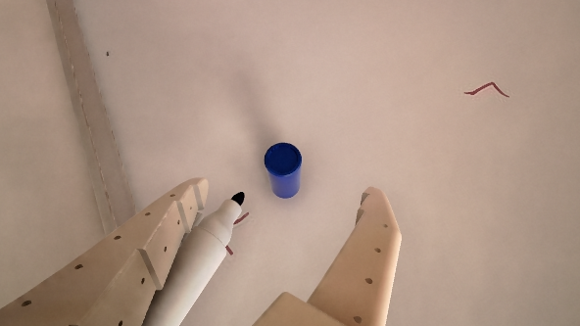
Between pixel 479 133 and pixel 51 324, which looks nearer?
pixel 51 324

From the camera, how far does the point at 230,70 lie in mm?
183

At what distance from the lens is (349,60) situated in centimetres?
18.5

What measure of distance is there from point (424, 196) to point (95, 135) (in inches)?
7.61

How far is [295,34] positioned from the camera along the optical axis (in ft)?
0.636

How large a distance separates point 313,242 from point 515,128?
0.142 meters

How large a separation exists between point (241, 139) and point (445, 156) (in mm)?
120

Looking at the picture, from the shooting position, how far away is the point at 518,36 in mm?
191

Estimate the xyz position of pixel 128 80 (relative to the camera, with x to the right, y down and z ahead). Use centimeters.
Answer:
(-10.6, -5.4, 18.1)

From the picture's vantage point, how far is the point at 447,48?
0.187 m

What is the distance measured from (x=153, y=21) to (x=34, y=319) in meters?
0.206

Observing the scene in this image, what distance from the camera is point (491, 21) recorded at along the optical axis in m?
0.196

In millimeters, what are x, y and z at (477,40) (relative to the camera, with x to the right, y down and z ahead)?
(132, -86, 190)

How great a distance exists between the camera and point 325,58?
18.6 centimetres

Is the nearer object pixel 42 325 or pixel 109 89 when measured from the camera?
pixel 42 325

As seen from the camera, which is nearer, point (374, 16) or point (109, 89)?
point (109, 89)

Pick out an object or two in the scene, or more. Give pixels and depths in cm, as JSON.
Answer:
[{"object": "blue cylinder", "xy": [278, 171], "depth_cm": 11.7}]

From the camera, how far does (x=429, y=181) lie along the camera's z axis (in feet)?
0.500
